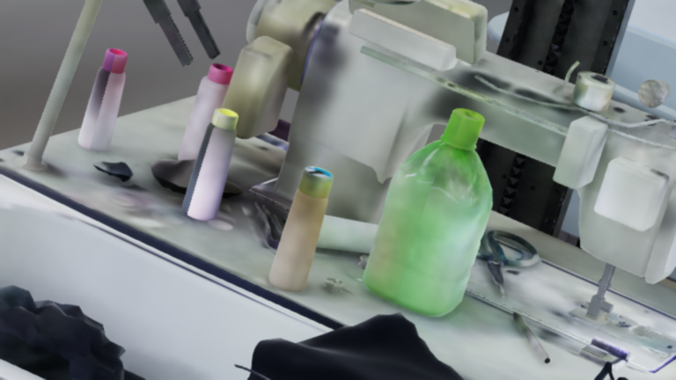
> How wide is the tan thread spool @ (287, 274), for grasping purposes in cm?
4 cm
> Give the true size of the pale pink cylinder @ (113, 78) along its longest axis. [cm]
11 cm
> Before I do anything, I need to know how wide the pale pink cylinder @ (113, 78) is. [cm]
3 cm
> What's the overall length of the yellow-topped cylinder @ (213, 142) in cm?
12 cm
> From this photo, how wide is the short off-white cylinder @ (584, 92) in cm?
4 cm
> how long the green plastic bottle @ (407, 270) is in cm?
17 cm
